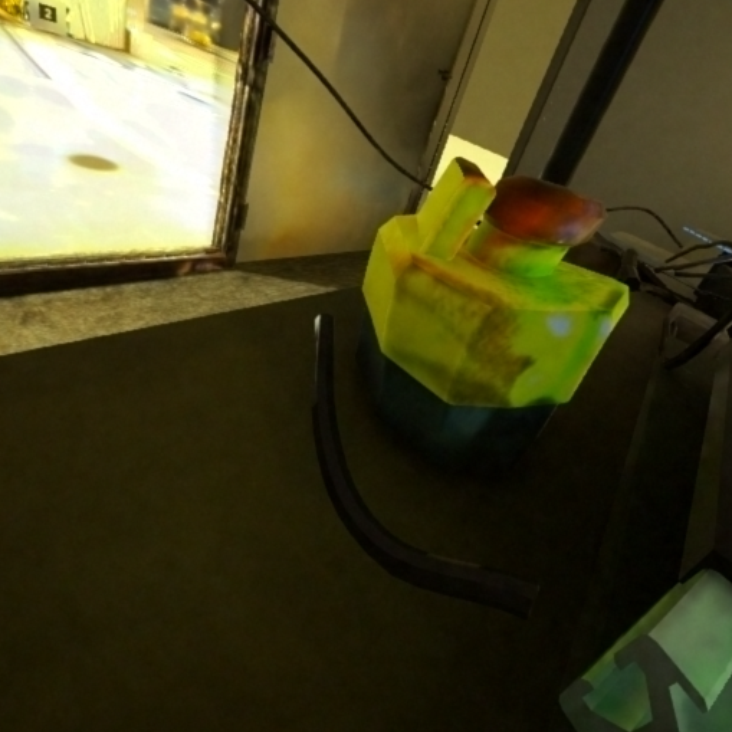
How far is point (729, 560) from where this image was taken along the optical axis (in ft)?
0.268

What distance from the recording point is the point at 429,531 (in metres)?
0.125

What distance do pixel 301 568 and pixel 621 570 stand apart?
84 millimetres

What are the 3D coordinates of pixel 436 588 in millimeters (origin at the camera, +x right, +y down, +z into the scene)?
(17, 51, 105)

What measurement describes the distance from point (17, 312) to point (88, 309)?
0.551 ft

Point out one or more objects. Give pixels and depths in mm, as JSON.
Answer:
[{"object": "stop button", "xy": [521, 334], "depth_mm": 111}]

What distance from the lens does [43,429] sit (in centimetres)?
11.8

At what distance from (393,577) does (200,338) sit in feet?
0.344

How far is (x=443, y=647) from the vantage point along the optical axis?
0.102m

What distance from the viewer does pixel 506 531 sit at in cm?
13.3

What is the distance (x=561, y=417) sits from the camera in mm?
192

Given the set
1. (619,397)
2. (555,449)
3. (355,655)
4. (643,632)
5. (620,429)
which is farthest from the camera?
(619,397)

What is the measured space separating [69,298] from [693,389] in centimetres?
168.3

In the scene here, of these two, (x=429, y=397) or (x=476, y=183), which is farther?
(x=429, y=397)

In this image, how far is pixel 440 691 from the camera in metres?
0.095

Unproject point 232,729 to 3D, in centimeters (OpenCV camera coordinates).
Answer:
(-2.2, 6.1, 8.2)

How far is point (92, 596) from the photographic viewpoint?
93mm

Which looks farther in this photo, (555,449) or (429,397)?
(555,449)
